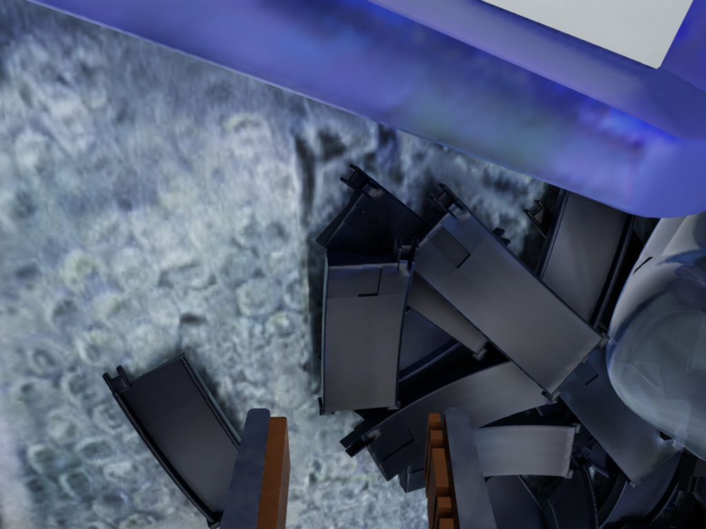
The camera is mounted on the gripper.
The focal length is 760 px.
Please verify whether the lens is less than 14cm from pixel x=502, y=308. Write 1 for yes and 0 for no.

0

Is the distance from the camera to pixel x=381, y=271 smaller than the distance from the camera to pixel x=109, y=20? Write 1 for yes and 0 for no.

0

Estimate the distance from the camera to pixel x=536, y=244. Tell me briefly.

The image puts pixel x=536, y=244 at a depth of 20.5cm.

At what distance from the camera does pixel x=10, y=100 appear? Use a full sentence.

Seen from the camera, pixel x=10, y=100 lies at a depth of 15.1cm.

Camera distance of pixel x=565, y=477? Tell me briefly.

From the viewpoint of this photo, pixel x=565, y=477 is 23.1cm away.

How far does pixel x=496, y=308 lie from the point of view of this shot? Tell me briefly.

The distance between the lens and pixel x=496, y=308 is 18.5cm.

